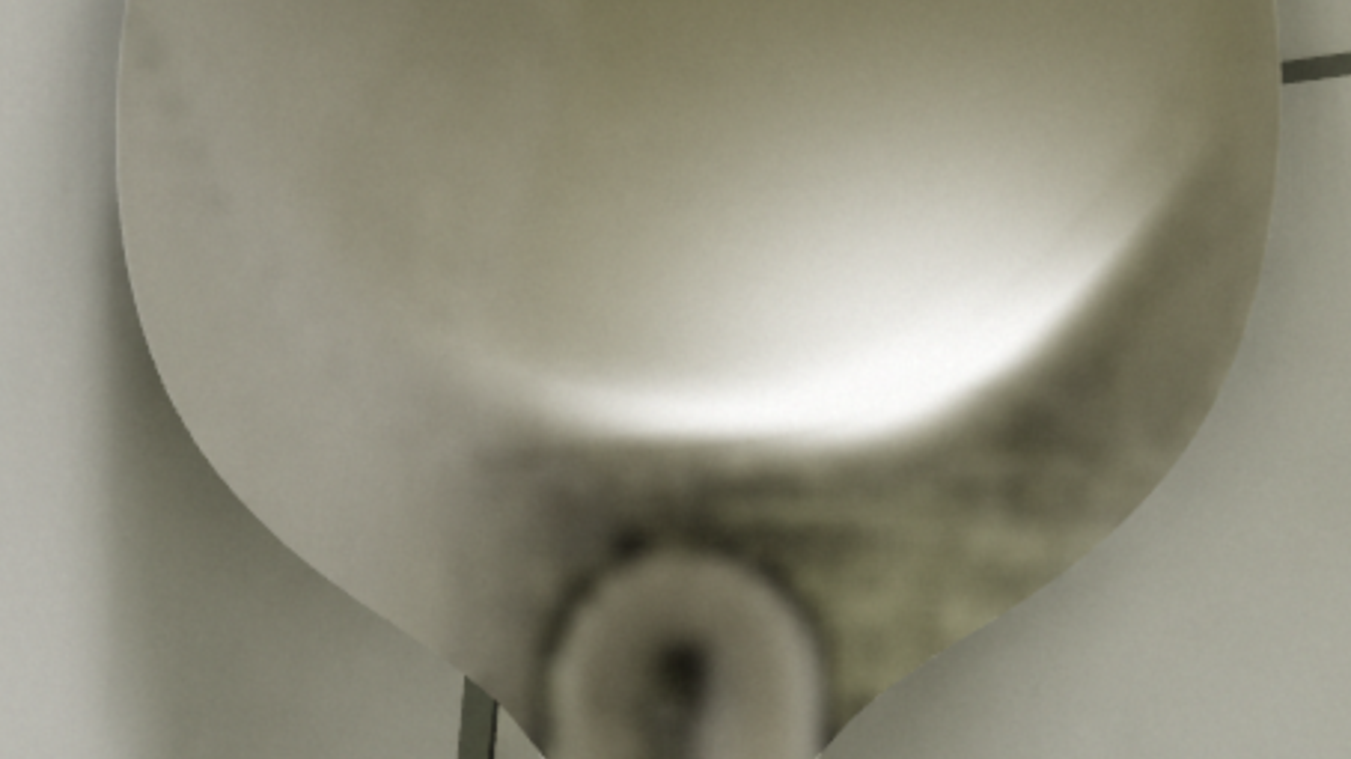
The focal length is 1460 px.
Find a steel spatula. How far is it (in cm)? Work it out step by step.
Location: (456, 153)
Edge pixels: (151, 354), (1237, 354)
Apparent span = 1237 - 151 = 1086 px
Physical span ≈ 7.6 cm
Depth = focal length × physical span / apparent span = 1460 × 7.6 / 1086 = 10.2 cm
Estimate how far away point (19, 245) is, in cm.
12.5
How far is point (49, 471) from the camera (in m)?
0.126
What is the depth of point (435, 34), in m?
0.115
